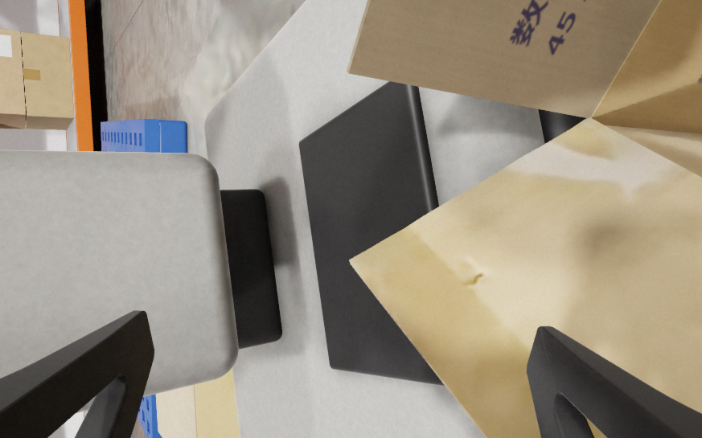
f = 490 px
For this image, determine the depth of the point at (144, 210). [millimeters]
322
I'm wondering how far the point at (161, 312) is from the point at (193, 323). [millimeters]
23
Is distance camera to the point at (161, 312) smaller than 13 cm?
no
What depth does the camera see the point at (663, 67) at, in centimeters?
26.3
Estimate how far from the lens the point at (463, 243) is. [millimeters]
220
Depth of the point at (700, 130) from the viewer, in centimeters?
33.4
